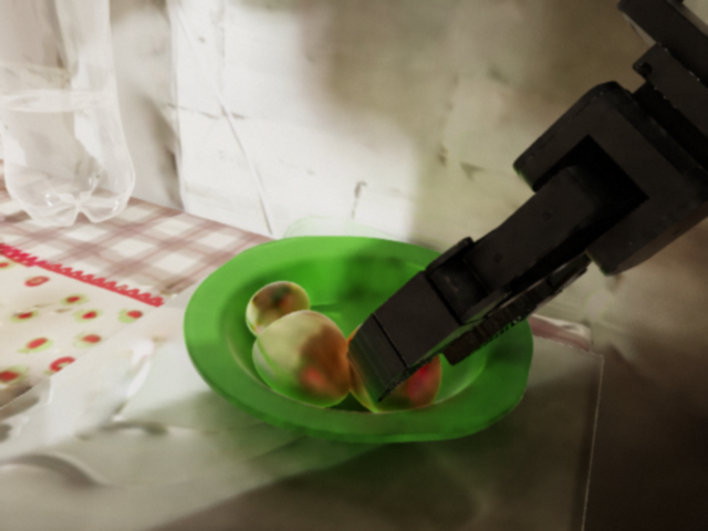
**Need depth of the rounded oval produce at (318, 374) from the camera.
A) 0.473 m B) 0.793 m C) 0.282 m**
C

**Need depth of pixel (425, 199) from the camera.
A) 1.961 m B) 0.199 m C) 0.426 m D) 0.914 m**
C

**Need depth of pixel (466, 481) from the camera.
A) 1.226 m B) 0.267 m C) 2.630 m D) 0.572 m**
B

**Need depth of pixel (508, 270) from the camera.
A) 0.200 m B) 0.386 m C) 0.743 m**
A

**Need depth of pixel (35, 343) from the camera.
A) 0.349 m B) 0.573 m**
A

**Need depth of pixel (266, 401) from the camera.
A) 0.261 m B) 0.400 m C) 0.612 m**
A

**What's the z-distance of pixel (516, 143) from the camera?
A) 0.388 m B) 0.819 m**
A

